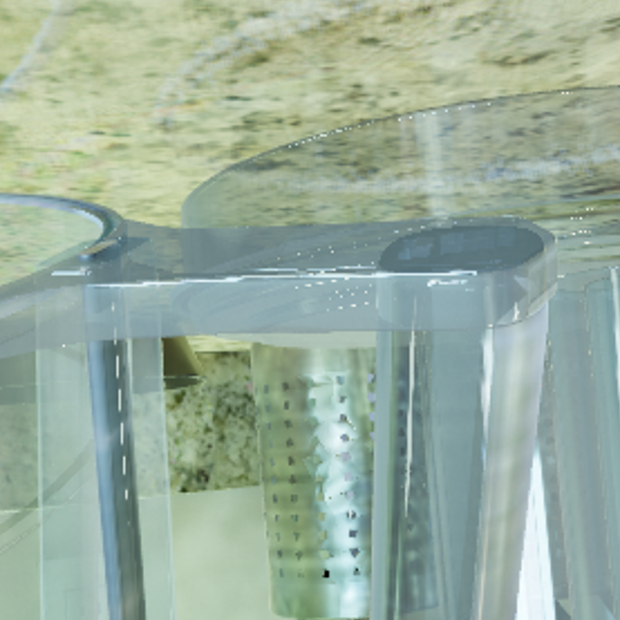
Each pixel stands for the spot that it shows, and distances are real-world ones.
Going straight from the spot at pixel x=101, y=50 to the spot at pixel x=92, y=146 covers six centimetres.
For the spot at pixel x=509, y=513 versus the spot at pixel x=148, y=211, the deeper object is the spot at pixel x=148, y=211.
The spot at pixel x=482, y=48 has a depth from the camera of twenty-one centimetres.
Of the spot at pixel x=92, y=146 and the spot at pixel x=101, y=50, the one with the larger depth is the spot at pixel x=92, y=146.
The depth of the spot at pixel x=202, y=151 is twenty-six centimetres.
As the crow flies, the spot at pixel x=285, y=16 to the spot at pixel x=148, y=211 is fourteen centimetres.
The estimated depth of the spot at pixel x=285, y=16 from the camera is nineteen centimetres.
